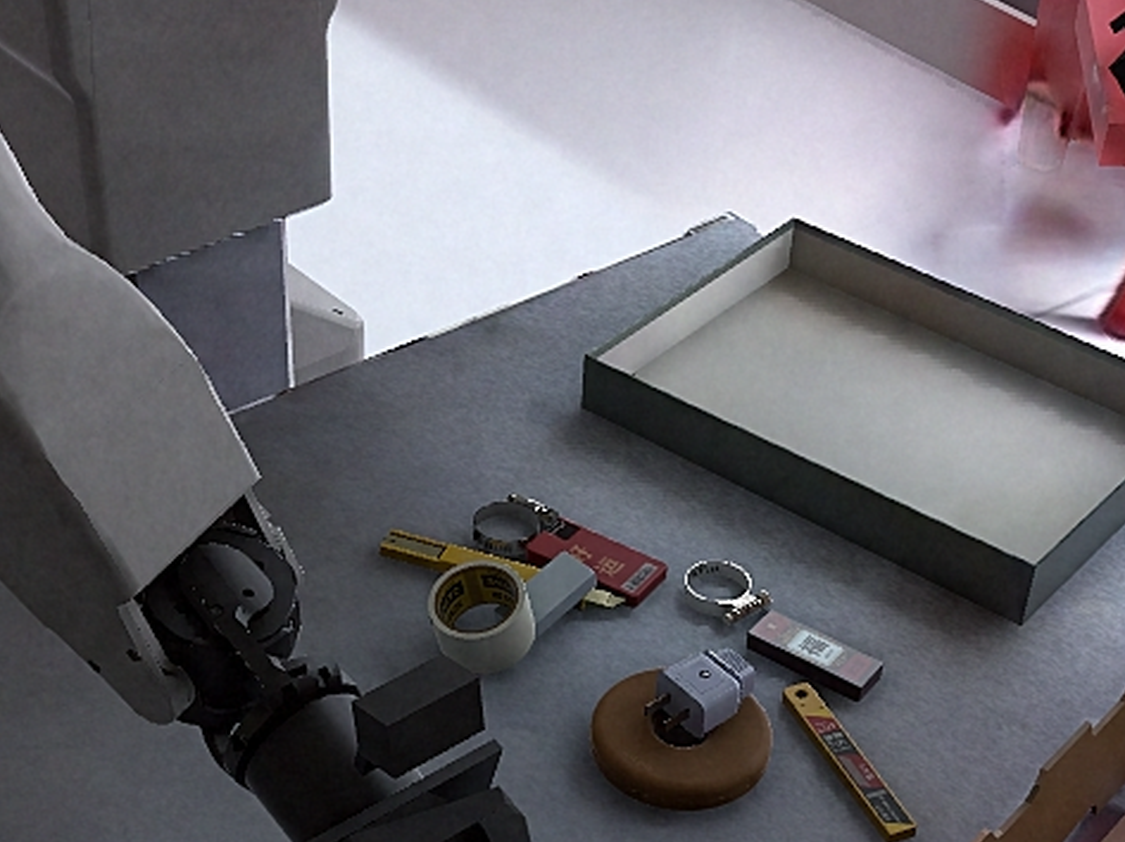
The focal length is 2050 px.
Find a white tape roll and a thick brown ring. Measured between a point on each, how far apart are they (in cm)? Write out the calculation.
White tape roll: at (498, 579), depth ≈ 101.5 cm
Thick brown ring: at (619, 745), depth ≈ 95.5 cm
Offset in the image plane ≈ 9.9 cm
Depth offset = 101.5 - 95.5 = 6.0 cm
Total distance = sqrt(offset in the image plane^2 + depth offset^2) = sqrt(9.9^2 + 6.0^2) = 11.6 cm
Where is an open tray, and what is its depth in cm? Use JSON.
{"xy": [807, 419], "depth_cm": 119.4}
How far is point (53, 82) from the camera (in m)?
1.09
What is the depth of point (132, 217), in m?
1.16
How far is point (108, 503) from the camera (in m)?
0.79
